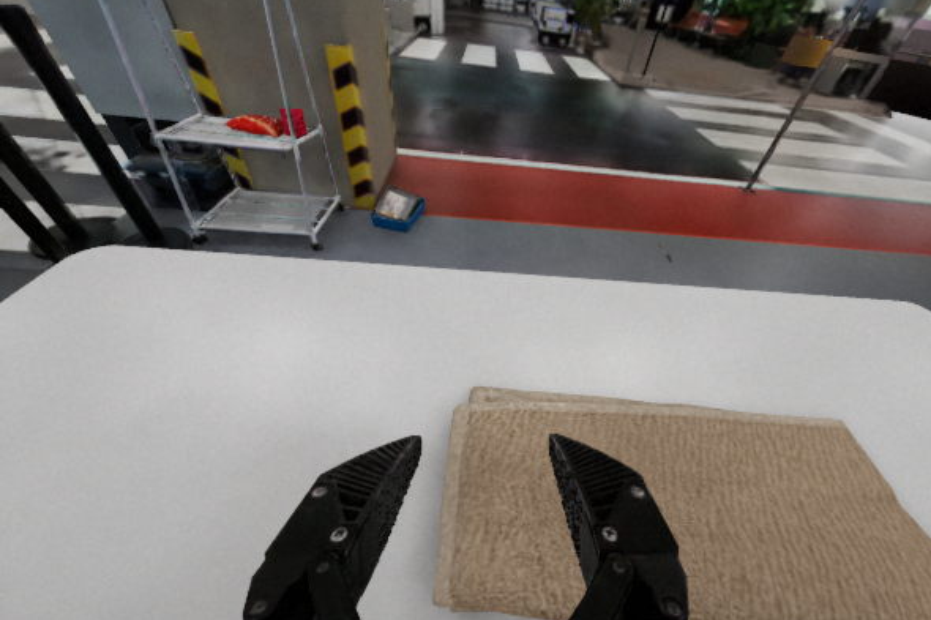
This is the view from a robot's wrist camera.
Q1. What is the two-direction offset between the gripper axis and the surface at (78,597) (metres)? Round it.
A1. 0.25 m left, then 0.11 m down.

Q2. Measure the gap from the fingertips to the surface at (166,551). I need it in metres. Round it.
A2. 0.24 m.

Q3. What is the projected distance from the fingertips to the surface at (278,352) along the approach direction (metres)? Round it.
A3. 0.17 m.

Q4. Would a move to the left bring the gripper in line with the surface at (278,352)? Reply YES or NO.
A4. YES.

